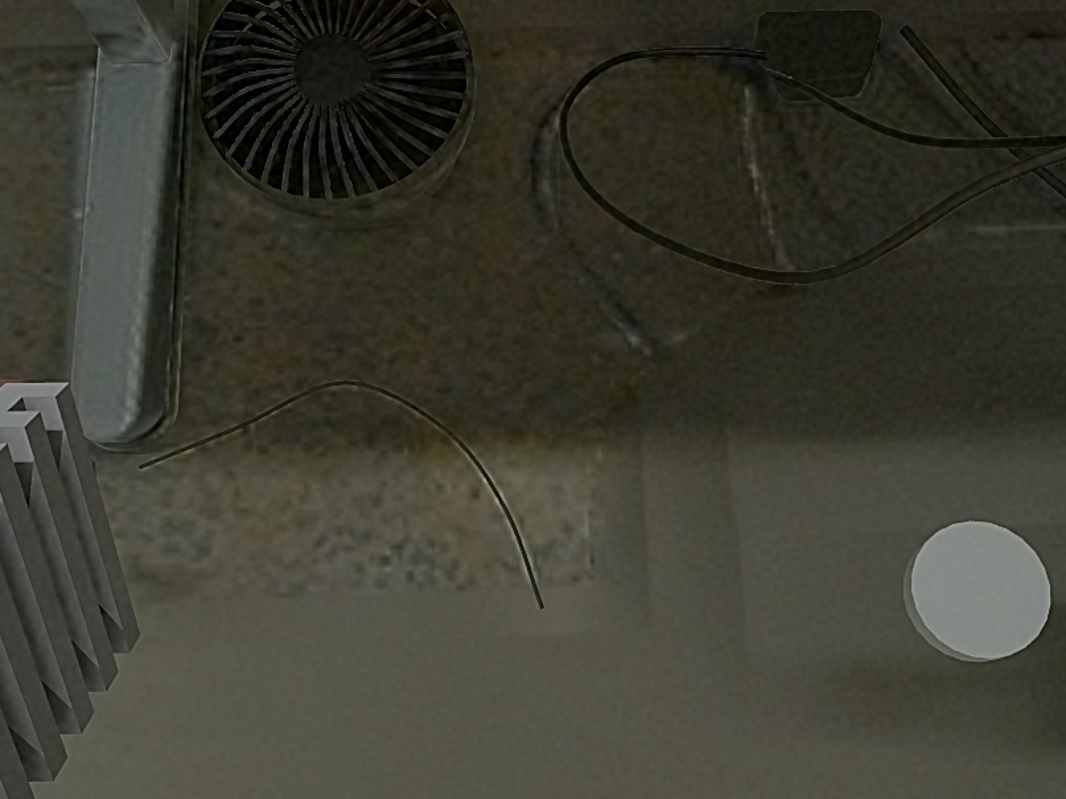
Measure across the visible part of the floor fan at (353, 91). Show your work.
Real size ~ 21.4 cm
Opposite edges: (212, 21), (462, 146)
Size in the image = sqrt((462 - 212)**2 + (146 - 21)**2) = 280 px
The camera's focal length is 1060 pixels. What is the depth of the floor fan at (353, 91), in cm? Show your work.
Depth = focal length * real size / size in the image = 1060 * 21.4 / 280 = 81.0 cm
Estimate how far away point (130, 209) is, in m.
0.81
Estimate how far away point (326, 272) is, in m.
0.83
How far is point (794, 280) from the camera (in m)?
0.54
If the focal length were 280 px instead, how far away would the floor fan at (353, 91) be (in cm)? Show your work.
Depth = focal length * real size / size in the image = 280 * 21.4 / 280 = 21.4 cm
